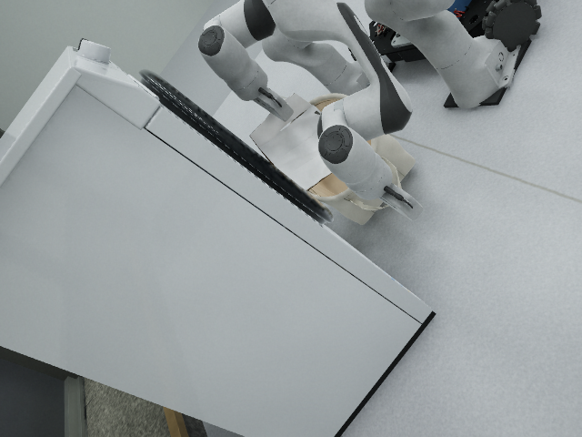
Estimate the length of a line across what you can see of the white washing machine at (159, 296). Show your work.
Physical size ≈ 45.3 cm
Edge pixels: (94, 381), (267, 160)
Size in the image = √((267 - 94)² + (381 - 160)²) = 281 px
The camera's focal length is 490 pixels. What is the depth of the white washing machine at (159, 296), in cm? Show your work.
Depth = focal length × physical size / size in the image = 490 × 45.3 / 281 = 79.0 cm
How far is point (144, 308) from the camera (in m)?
0.778
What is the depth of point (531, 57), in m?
1.249
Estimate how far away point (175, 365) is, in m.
0.837
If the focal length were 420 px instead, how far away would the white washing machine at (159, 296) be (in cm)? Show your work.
Depth = focal length × physical size / size in the image = 420 × 45.3 / 281 = 67.7 cm
